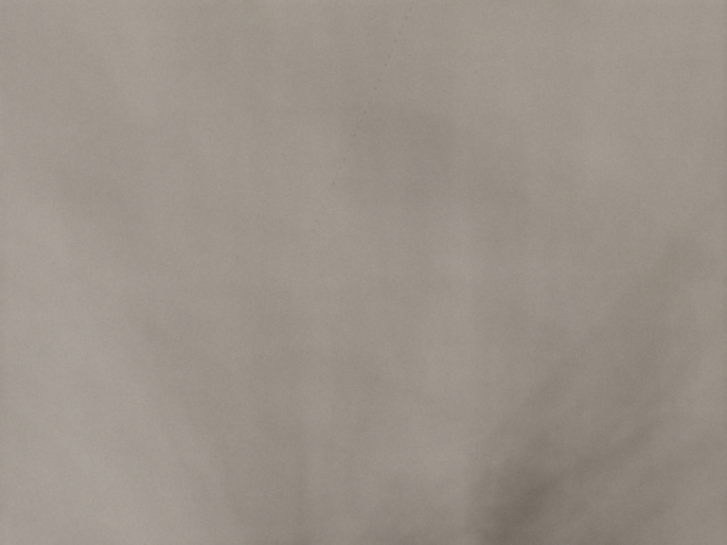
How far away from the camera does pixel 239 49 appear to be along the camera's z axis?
84mm

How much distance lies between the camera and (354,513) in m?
0.102

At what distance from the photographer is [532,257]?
91 mm

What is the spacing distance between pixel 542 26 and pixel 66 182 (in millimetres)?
50

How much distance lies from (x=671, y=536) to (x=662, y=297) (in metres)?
0.031

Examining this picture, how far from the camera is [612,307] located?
93 millimetres

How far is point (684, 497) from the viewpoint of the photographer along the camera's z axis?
101 millimetres

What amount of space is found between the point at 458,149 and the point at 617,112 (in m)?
0.016

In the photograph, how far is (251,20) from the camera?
3.29 inches

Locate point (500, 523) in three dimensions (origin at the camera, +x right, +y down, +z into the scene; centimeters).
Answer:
(1.6, 3.0, 10.3)

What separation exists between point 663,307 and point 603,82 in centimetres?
2.5

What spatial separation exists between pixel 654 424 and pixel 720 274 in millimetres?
19

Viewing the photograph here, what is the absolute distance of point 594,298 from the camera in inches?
3.66

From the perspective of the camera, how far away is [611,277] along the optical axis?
0.092 meters

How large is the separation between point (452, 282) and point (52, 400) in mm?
46

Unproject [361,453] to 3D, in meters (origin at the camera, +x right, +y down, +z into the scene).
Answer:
(0.000, 0.021, 0.100)

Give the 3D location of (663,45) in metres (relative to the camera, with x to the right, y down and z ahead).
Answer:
(0.029, -0.022, 0.084)

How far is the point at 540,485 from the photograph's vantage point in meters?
0.101
